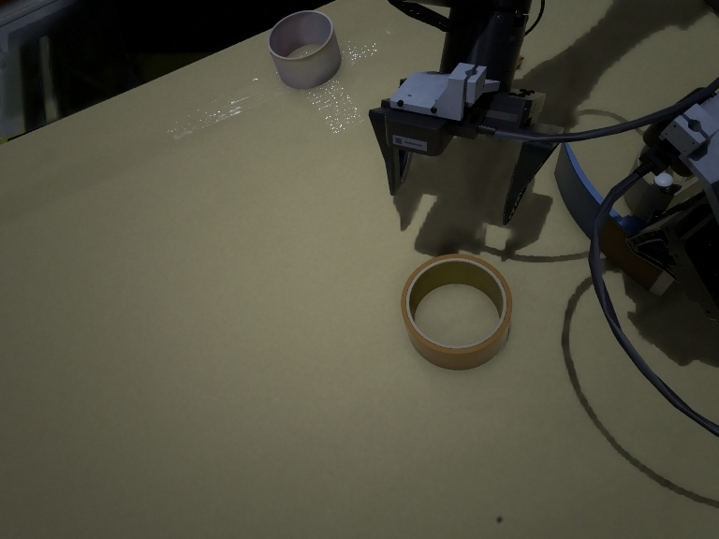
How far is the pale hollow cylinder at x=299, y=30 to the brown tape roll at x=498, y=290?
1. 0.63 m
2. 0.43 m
2. 0.43 m
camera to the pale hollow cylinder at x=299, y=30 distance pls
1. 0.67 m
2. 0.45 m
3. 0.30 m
1. 0.67 m
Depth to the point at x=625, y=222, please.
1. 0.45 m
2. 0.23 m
1. 0.45 m
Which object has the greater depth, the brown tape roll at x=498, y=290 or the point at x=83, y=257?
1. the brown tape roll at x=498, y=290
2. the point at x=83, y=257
2. the point at x=83, y=257
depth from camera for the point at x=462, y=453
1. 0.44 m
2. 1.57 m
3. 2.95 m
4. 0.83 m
1. 0.44 m
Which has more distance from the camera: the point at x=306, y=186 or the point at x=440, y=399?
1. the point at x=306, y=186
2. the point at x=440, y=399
1. the point at x=306, y=186
